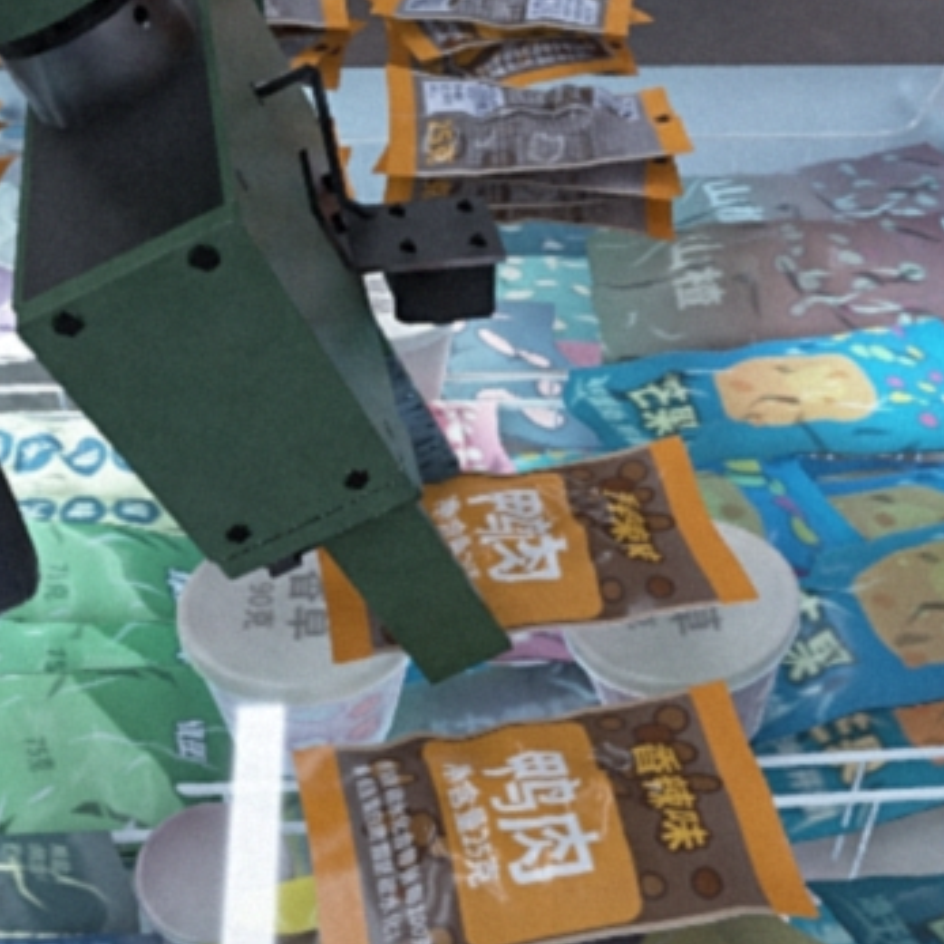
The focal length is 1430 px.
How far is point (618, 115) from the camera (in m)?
0.560
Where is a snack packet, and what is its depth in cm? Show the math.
Position in the image: (608, 806)
Endpoints: (313, 875), (772, 797)
Size in the image = sqrt((772 - 313)**2 + (875 - 797)**2) = 466 px
True size ~ 11.4 cm
Distance = focal length * true size / size in the image = 1430 * 11.4 / 466 = 35.0 cm
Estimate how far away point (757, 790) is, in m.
0.357
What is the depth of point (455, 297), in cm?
33.0
